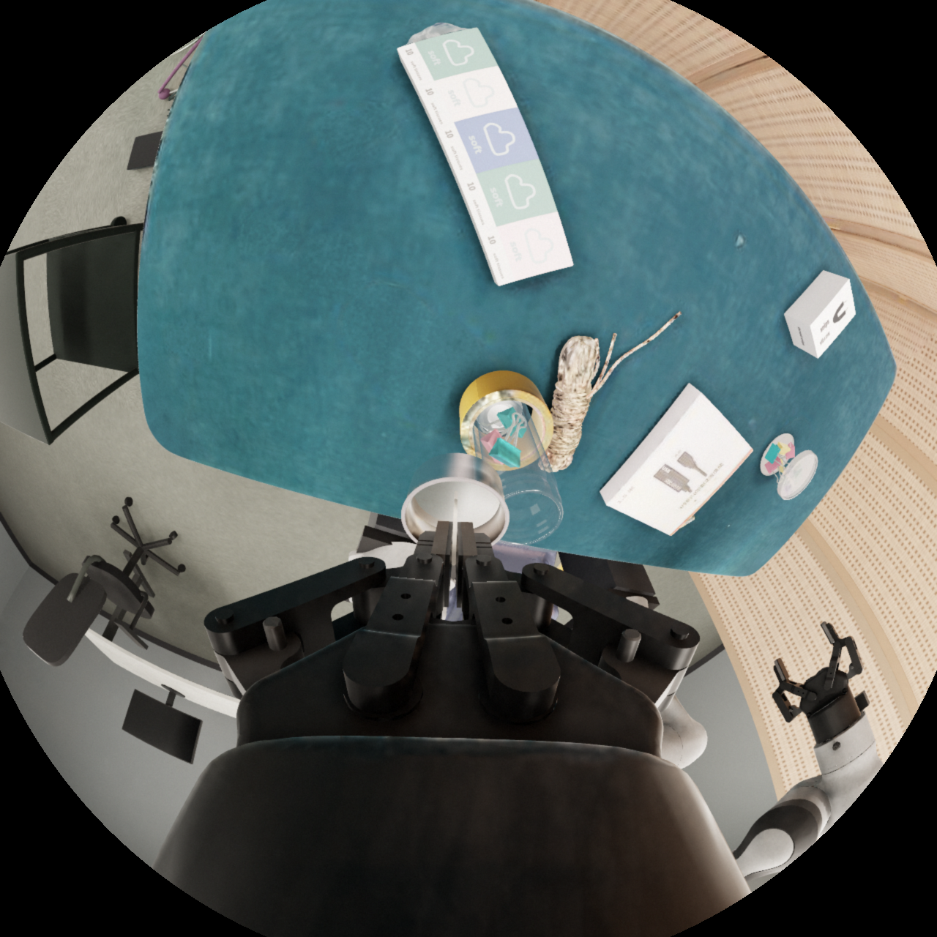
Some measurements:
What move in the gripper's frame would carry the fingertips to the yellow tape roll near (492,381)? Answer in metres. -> In the end effector's frame, the offset from the fingertips to the yellow tape roll near (492,381) is 0.037 m to the right, 0.080 m up and 0.234 m forward.
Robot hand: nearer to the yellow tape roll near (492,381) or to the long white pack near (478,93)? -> The yellow tape roll, it's closer.
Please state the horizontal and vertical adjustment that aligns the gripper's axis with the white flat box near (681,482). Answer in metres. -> Move the gripper 0.332 m to the right and 0.049 m down.
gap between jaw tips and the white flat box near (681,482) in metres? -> roughly 0.448 m
